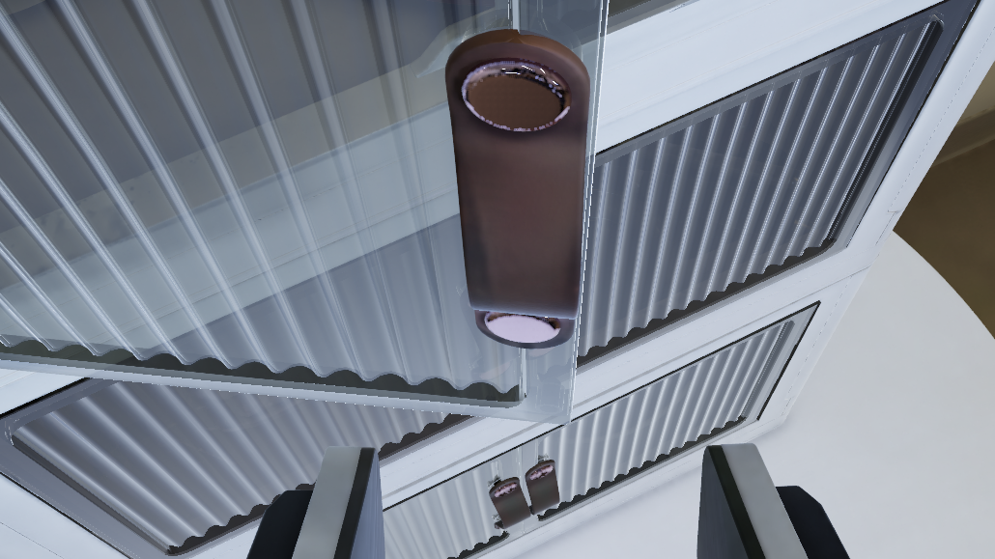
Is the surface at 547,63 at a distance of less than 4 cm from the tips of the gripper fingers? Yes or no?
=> no
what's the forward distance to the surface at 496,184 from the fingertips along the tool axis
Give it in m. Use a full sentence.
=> The approach-axis offset between the TCP and the surface at 496,184 is 0.031 m.
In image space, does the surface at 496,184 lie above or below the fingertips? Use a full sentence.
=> In the picture, the surface at 496,184 is above the fingertips.
